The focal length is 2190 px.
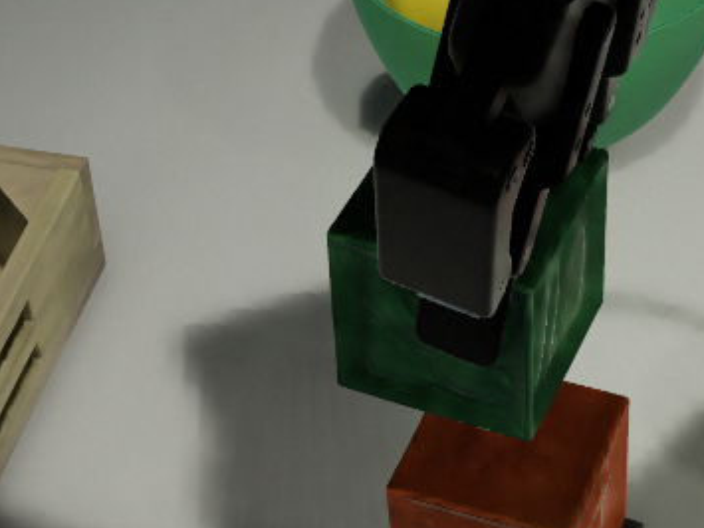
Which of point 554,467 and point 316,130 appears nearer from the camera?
point 554,467

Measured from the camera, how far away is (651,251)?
80.8cm

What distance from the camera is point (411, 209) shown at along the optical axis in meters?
0.448

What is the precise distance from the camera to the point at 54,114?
2.898 ft

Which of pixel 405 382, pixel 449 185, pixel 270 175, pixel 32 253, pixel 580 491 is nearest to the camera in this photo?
pixel 449 185

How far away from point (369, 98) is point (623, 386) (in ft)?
0.603

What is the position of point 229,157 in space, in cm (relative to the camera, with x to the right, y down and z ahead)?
(-4.8, -4.2, 85.8)

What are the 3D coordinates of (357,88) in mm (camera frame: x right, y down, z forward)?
(2, -71, 885)

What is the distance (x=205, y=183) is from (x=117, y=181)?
0.113ft

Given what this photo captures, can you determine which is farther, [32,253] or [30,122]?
[30,122]

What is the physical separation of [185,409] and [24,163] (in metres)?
0.106

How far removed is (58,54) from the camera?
0.911 metres

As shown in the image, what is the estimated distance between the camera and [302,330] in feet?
2.587

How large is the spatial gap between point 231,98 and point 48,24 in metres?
0.096

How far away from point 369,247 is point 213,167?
1.121 feet

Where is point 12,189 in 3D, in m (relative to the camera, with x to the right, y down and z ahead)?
(-0.119, -0.026, 0.771)

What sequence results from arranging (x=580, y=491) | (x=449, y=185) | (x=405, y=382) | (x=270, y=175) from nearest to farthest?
1. (x=449, y=185)
2. (x=405, y=382)
3. (x=580, y=491)
4. (x=270, y=175)

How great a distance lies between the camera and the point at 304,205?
836 millimetres

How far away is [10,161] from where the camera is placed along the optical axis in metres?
0.781

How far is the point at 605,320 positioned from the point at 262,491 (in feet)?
0.465

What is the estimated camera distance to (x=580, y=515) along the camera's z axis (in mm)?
585

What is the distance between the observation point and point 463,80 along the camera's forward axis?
0.443 m

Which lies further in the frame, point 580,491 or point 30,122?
point 30,122
